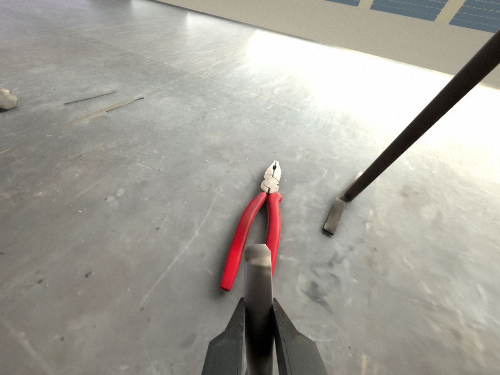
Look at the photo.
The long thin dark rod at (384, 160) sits 25 cm from the gripper's fingertips.
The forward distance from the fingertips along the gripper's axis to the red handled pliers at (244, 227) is 14 cm.
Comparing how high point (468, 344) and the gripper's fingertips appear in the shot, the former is lower.
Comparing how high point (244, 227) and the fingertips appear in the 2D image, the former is higher.
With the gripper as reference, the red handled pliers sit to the left.
